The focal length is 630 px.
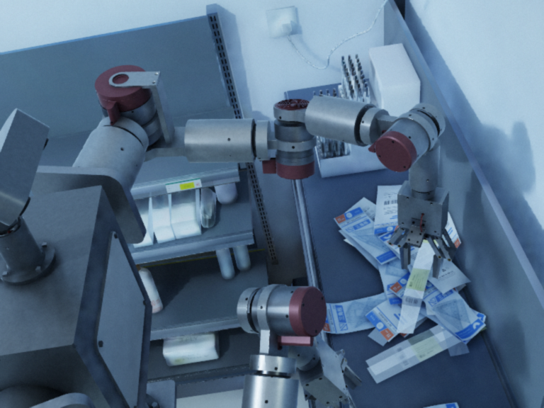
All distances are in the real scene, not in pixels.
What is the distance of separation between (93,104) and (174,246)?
0.49m

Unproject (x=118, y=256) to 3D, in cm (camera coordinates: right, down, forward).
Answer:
(-22.0, 7.5, 91.1)

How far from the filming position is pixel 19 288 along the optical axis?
0.77 metres

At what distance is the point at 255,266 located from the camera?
2300 mm

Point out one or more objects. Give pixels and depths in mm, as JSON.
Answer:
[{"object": "white cylinder", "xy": [246, 263], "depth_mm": 2263}, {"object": "clear ruler packet", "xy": [410, 353], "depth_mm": 1222}, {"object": "white wall socket", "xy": [275, 31], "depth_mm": 1859}]

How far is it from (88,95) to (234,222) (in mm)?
573

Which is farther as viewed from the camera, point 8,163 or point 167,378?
point 167,378

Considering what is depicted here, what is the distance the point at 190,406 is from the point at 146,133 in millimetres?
1526

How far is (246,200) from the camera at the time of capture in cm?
198.5

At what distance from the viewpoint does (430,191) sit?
3.583 ft

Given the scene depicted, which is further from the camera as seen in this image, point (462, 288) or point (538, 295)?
point (462, 288)

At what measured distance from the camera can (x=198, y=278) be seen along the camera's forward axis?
2291 millimetres

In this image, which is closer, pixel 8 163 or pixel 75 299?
pixel 8 163

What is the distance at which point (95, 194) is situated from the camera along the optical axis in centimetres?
88.4

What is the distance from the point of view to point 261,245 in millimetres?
2464

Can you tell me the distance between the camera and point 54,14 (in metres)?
1.78

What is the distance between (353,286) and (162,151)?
50.5cm

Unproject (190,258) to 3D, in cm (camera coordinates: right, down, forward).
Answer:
(-30.3, 20.5, 237.0)
